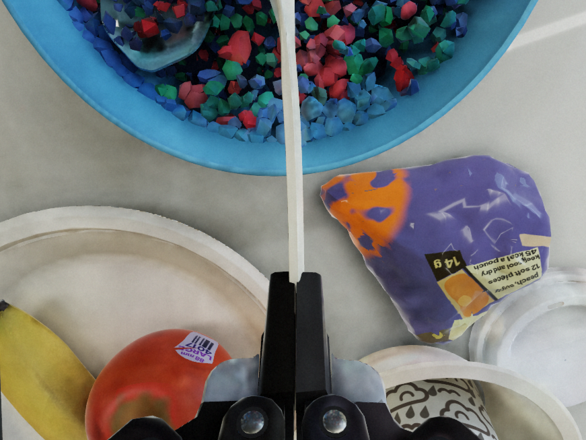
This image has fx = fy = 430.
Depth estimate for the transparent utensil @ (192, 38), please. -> approx. 15.1cm
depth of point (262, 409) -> approx. 8.0cm
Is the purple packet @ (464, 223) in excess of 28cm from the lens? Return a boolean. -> false
